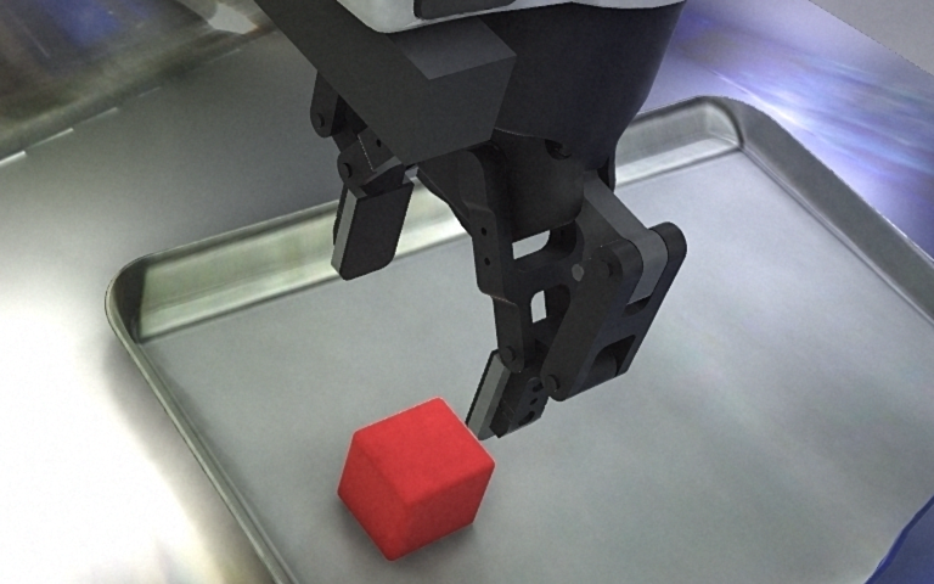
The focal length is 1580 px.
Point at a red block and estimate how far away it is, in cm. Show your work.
Location: (427, 475)
Endpoints: (349, 509), (480, 443)
Apparent size = √((480 - 349)² + (509 - 443)²) = 147 px
Physical size ≈ 5.4 cm
Distance = focal length × physical size / apparent size = 1580 × 5.4 / 147 = 58.0 cm
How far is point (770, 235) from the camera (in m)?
0.745
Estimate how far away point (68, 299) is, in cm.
62.0
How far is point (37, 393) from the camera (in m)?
0.584
